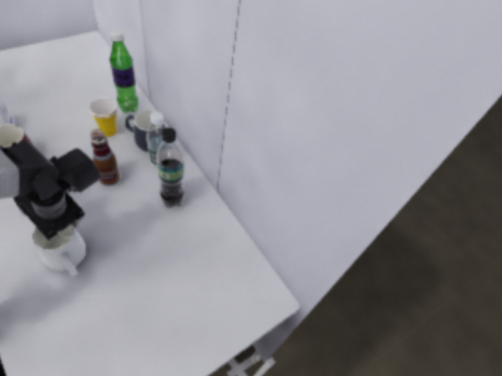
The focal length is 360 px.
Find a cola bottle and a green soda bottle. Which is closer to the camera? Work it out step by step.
Cola bottle: pixel (167, 168), depth ≈ 81.2 cm
Green soda bottle: pixel (117, 68), depth ≈ 97.5 cm
Compare the depths: 81.2 < 97.5
Closer: cola bottle
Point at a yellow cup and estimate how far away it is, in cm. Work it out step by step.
Location: (108, 108)
Opposite edges: (88, 107), (116, 107)
Apparent size = 116 − 88 = 28 px
True size ≈ 7.4 cm
Depth = focal length × true size / apparent size = 360 × 7.4 / 28 = 95.1 cm
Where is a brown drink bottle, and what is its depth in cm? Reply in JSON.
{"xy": [98, 137], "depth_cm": 83.2}
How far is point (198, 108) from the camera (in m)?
0.872
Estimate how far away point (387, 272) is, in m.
1.806
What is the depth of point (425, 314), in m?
1.709
